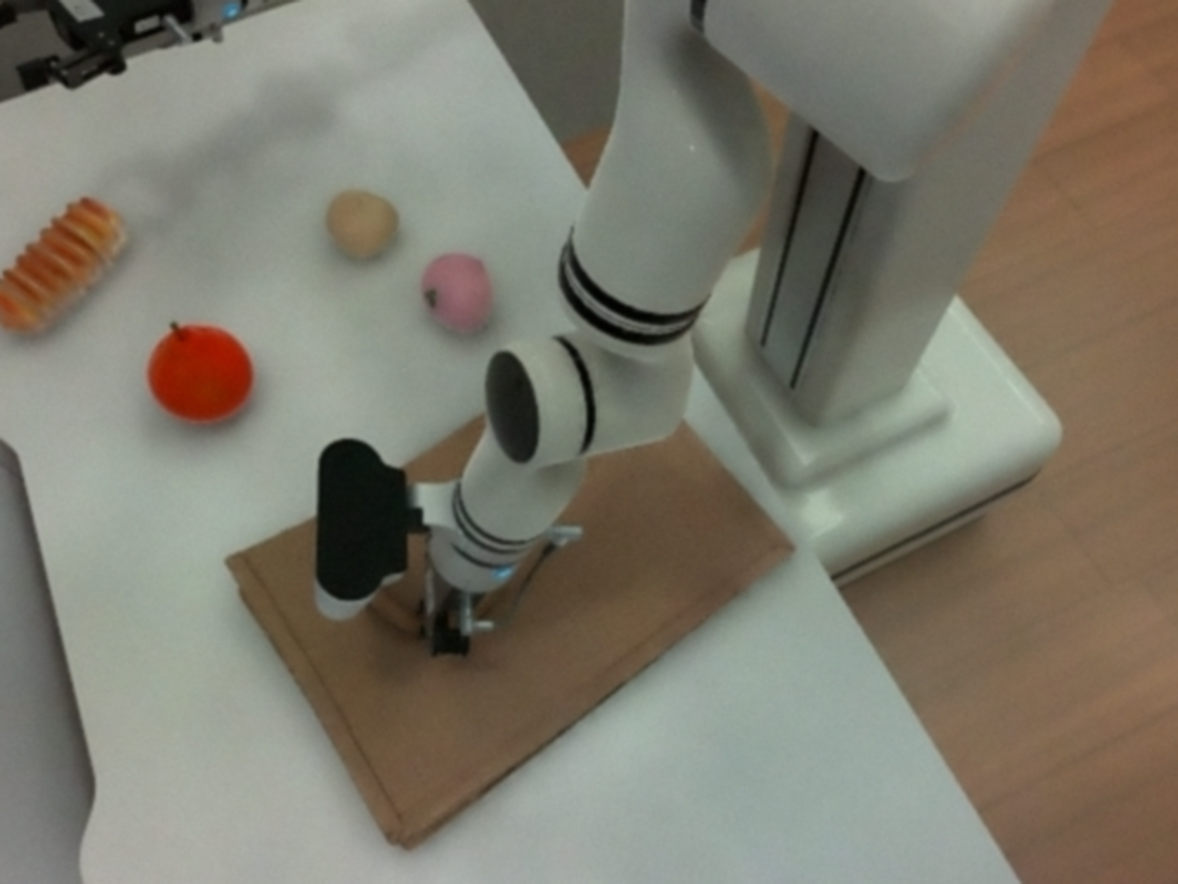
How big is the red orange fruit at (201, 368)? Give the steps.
True span ~ 8.3 cm
Edge pixels: (189, 420), (212, 325)
Span in the image = sqrt((212 - 189)**2 + (420 - 325)**2) = 98 px
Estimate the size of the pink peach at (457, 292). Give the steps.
True span ~ 6.7 cm
Edge pixels: (457, 252), (457, 330)
Span in the image = 330 - 252 = 78 px
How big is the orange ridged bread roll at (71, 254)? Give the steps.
True span ~ 15.0 cm
Edge pixels: (4, 327), (113, 210)
Span in the image = sqrt((113 - 4)**2 + (327 - 210)**2) = 160 px
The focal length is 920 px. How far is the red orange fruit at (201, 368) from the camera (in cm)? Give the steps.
Distance from the camera = focal length * true span / span in the image = 920 * 8.3 / 98 = 77.9 cm
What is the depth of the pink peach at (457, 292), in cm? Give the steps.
Distance from the camera = focal length * true span / span in the image = 920 * 6.7 / 78 = 79.0 cm
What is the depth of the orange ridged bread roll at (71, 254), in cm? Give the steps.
Distance from the camera = focal length * true span / span in the image = 920 * 15.0 / 160 = 86.2 cm
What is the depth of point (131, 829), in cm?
67.9
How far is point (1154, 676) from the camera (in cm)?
142.6
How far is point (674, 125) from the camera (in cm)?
28.4
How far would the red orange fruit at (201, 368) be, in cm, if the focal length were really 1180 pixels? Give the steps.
Distance from the camera = focal length * true span / span in the image = 1180 * 8.3 / 98 = 99.9 cm
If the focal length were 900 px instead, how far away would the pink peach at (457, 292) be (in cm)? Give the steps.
Distance from the camera = focal length * true span / span in the image = 900 * 6.7 / 78 = 77.3 cm
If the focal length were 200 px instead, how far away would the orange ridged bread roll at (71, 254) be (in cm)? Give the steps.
Distance from the camera = focal length * true span / span in the image = 200 * 15.0 / 160 = 18.8 cm
